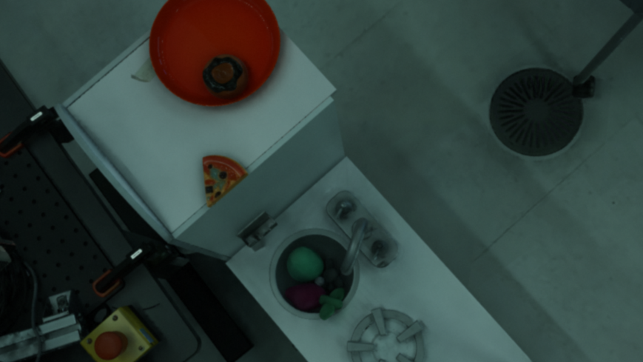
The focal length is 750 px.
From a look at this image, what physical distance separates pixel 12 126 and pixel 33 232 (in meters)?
0.174

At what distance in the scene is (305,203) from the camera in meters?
1.393

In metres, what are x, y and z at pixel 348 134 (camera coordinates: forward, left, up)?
(1.867, -0.068, 0.115)

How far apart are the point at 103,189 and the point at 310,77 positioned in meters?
0.966

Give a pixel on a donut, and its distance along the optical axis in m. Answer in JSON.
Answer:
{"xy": [231, 70], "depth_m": 1.025}

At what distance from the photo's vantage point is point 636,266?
69.20 inches

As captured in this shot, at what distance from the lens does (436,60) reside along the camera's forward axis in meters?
1.881

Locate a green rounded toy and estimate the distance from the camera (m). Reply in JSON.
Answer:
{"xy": [300, 258], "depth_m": 1.367}

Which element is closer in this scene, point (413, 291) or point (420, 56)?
point (413, 291)

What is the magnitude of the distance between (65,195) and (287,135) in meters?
0.375

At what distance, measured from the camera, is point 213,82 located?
1.022 metres

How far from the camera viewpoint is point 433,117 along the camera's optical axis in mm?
1857

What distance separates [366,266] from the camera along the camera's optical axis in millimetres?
1364

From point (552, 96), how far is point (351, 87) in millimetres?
495

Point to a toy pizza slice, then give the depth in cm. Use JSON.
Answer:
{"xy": [214, 175], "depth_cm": 101.3}

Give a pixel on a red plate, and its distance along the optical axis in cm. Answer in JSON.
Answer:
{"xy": [219, 18], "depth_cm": 106.5}

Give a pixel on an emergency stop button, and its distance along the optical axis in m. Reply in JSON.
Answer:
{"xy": [114, 357], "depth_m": 1.009}

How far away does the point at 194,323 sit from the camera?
181.8 centimetres

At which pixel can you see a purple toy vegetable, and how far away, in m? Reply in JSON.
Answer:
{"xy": [312, 292], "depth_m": 1.354}

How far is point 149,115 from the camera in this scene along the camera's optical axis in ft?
3.454

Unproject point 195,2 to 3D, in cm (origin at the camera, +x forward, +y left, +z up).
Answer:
(107.3, 17.8, 25.2)

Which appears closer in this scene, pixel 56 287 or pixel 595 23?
pixel 56 287

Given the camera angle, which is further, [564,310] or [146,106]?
[564,310]
